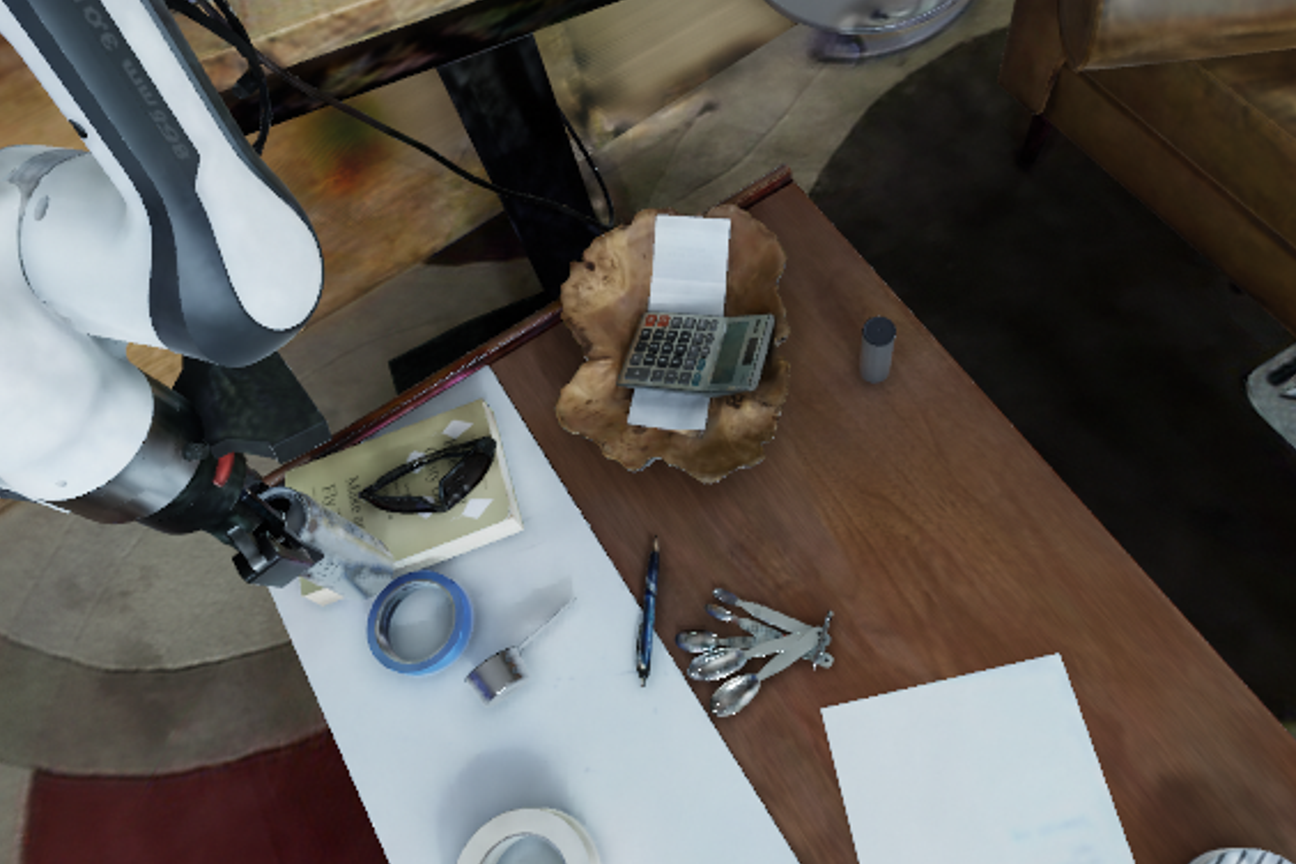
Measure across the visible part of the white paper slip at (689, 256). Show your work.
Actual size ≈ 9.8 cm
Endpoints: (686, 312), (692, 218)
Size in pixels = √((692 − 686)² + (312 − 218)²) = 94 px
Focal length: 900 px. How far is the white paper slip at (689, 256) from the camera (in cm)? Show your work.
Depth = focal length × actual size / size in pixels = 900 × 9.8 / 94 = 93.8 cm
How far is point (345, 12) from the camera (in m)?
0.762
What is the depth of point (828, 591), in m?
0.832
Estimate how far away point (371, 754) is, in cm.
81.1
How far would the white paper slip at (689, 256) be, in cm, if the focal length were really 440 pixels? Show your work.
Depth = focal length × actual size / size in pixels = 440 × 9.8 / 94 = 45.9 cm
